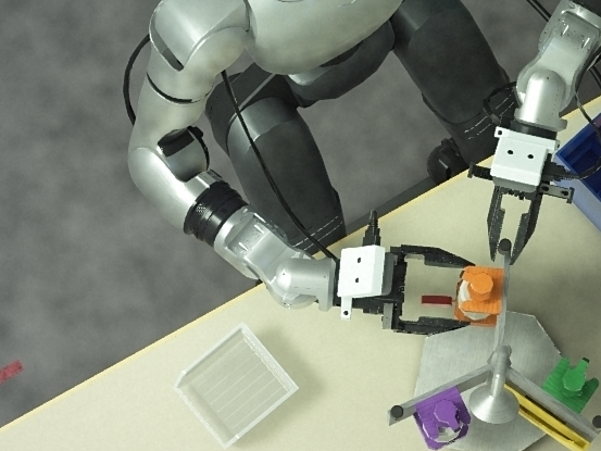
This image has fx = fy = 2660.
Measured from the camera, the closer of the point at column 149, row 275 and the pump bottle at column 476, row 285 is the pump bottle at column 476, row 285.
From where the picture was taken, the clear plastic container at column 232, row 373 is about 2.8m away.
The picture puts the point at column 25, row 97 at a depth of 3.7m.
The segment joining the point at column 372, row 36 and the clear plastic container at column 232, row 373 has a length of 0.4m.
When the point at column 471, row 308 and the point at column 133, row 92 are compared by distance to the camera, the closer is the point at column 471, row 308.
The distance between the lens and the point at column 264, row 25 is 2.6m.
